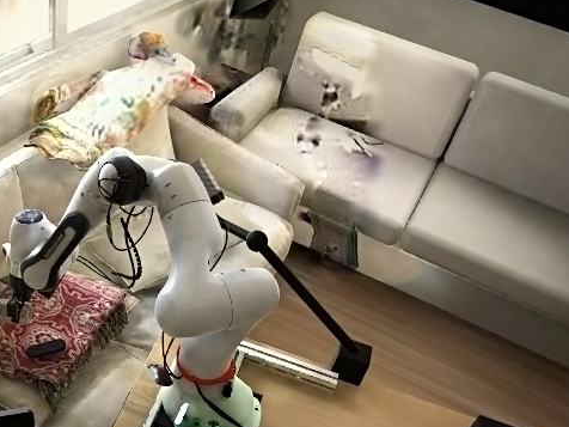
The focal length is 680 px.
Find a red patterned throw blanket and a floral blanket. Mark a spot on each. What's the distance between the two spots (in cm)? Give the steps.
Red patterned throw blanket: at (97, 310), depth ≈ 205.5 cm
Floral blanket: at (114, 115), depth ≈ 241.9 cm
Gap across the image ≈ 66.2 cm
Depth gap = 241.9 - 205.5 = 36.4 cm
Total distance = √(gap across the image² + depth gap²) = √(66.2² + 36.4²) = 75.5 cm
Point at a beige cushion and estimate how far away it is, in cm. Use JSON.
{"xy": [6, 395], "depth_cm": 187.4}
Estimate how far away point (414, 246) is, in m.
2.84
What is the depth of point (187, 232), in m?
1.30
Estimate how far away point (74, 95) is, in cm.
247.6
